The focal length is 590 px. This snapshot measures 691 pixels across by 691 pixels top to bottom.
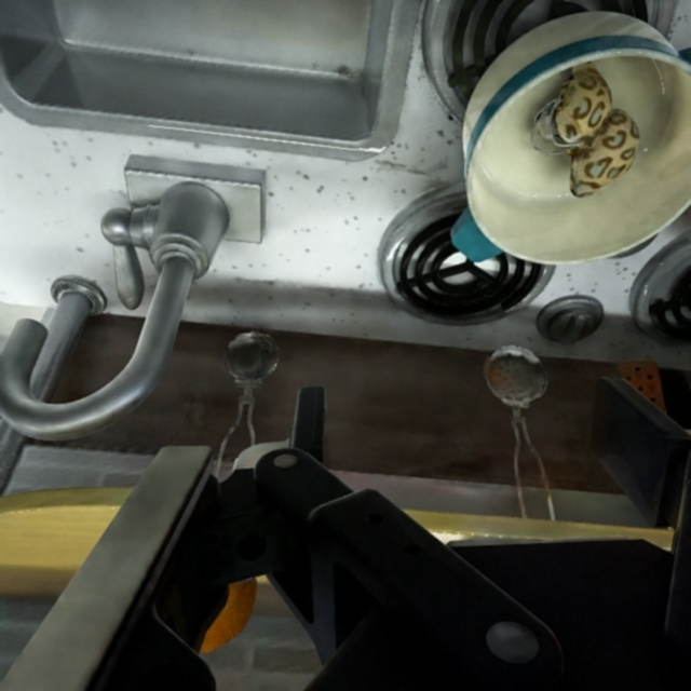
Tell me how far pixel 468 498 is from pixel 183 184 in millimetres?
283

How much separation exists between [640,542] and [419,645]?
4.2 cm

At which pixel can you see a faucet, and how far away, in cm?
[178,227], 36.1 cm

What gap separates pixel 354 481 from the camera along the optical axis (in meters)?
0.41

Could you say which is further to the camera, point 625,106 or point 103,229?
point 103,229

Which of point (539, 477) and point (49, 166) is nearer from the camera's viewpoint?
point (49, 166)

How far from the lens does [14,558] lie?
0.29 metres

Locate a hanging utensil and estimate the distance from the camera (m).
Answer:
(503, 380), 0.439 m

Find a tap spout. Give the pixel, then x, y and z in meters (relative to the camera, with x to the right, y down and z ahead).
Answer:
(44, 416), at (-0.150, 0.035, 0.296)

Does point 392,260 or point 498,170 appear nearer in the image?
point 498,170

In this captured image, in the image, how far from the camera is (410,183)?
40.4 centimetres

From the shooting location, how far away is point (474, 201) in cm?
32.8

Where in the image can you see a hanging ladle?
[254,365]

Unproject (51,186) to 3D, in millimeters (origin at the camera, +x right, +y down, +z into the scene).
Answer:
(-207, -112, 418)

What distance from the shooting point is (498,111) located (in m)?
0.28

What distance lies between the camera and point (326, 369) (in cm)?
50.6

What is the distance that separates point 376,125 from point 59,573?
0.31 metres

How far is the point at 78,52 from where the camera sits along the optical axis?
404 mm

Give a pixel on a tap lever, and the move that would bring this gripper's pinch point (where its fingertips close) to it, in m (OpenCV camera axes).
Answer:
(118,231), offset (-0.177, -0.089, 0.212)

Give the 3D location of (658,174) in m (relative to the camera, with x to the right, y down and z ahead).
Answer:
(0.180, -0.099, 0.342)

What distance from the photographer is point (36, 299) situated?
505 millimetres

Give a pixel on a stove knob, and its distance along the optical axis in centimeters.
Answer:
(570, 330), 48.2 centimeters
